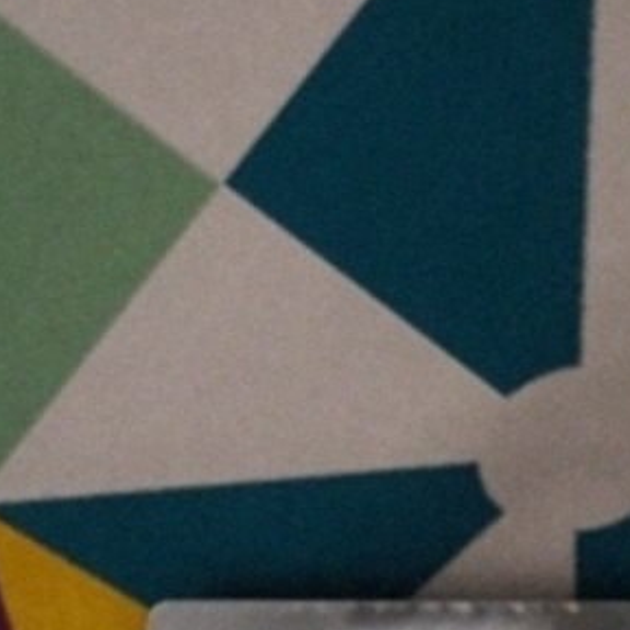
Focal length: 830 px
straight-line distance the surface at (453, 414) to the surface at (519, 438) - 1.6 cm
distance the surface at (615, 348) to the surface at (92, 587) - 12.9 cm
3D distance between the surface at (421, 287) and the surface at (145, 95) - 6.4 cm
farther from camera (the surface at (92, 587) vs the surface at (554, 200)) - the surface at (92, 587)
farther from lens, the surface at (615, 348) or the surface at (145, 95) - the surface at (615, 348)
